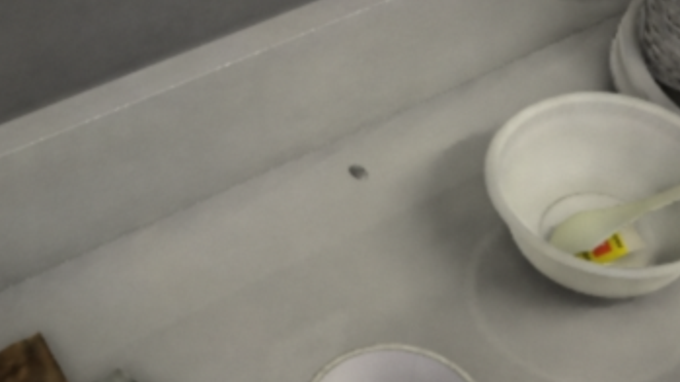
Estimate, in the real 3D scene, the distance from the surface at x=30, y=359 to the surface at x=540, y=121. In cm, please. A rough figure will do. About 34 centimeters
Range to the brown crumpled scrap at x=30, y=373? In cm, please. A rough figure will do. About 91 centimeters
Please estimate how far the brown crumpled scrap at x=30, y=373 lies from the surface at x=663, y=225. In cm, please. A rough figure will do. About 39 centimeters
Relative to the camera, is the surface at x=398, y=367 nearer than the surface at x=509, y=154? Yep
What's the depth of the surface at x=663, y=47 in this frame? In cm, please. A rough figure will do. About 107 centimeters
